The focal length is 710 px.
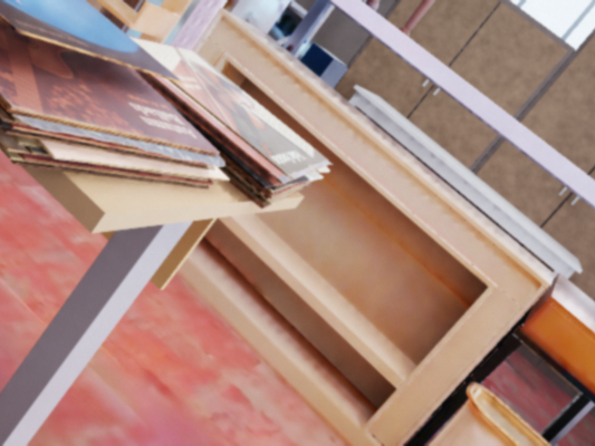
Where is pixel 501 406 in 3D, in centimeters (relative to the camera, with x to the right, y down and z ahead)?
(59.4, 53.4, 206.1)

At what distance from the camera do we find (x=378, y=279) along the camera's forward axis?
2.423 m

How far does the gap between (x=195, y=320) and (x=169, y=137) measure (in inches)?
62.44

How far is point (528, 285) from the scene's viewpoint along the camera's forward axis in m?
2.060

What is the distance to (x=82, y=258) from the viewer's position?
7.079 ft

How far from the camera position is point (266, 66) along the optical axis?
7.740ft

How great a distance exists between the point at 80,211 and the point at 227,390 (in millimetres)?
1485

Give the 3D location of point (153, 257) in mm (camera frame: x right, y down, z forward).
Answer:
(-195, 46, 974)

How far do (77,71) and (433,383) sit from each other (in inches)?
66.31

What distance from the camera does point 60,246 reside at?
6.994 feet

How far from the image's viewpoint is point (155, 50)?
1.071m

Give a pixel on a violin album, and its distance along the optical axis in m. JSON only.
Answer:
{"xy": [278, 134], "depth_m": 1.159}

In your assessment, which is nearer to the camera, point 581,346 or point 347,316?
point 581,346

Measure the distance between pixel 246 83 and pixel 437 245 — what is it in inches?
35.75

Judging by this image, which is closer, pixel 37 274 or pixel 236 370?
pixel 37 274

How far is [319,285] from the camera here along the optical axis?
2407 millimetres

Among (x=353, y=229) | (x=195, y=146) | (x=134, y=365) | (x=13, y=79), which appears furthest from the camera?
(x=353, y=229)

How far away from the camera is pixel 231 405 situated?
202.0 cm
